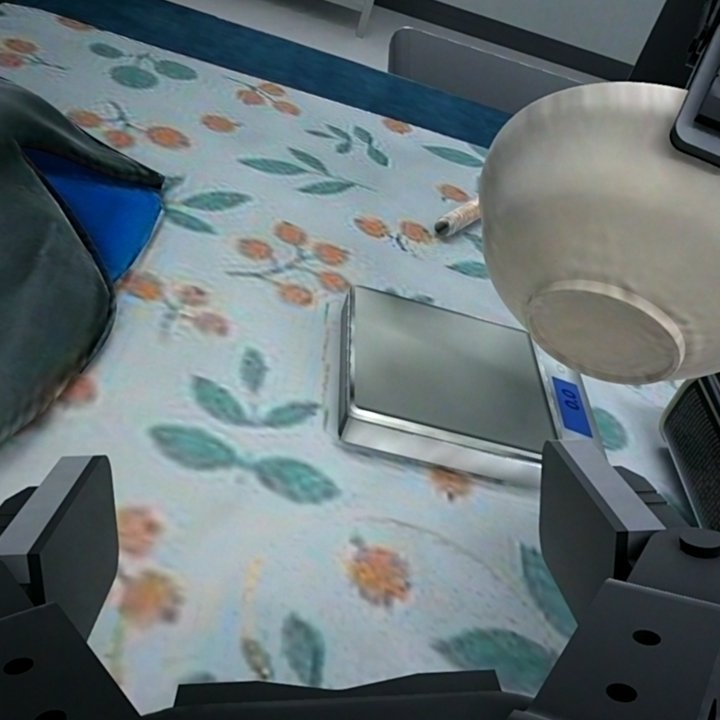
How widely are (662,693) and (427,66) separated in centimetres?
154.6

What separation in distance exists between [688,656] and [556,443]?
0.07 meters

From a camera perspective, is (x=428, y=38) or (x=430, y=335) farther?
(x=428, y=38)

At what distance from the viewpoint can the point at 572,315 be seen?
0.925ft

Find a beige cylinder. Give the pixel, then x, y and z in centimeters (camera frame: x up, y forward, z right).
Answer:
(453, 220), at (8.7, 55.0, 5.9)

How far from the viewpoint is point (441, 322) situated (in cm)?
44.3

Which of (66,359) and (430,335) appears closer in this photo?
(66,359)

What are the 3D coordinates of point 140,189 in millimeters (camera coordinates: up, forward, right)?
(94, 486, -121)

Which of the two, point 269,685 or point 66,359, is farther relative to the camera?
point 66,359

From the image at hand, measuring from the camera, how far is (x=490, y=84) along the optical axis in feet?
5.07

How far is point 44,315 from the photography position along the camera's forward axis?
359mm

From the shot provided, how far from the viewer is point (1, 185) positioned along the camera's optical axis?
0.41 metres

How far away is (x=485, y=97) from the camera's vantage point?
1.48m

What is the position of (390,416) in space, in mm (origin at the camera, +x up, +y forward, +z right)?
(-24, 374, 13)

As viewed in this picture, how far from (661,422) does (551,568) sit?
31.1 centimetres

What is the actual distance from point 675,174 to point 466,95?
1.28 meters

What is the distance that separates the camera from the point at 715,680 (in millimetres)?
79

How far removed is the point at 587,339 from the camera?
0.950 ft
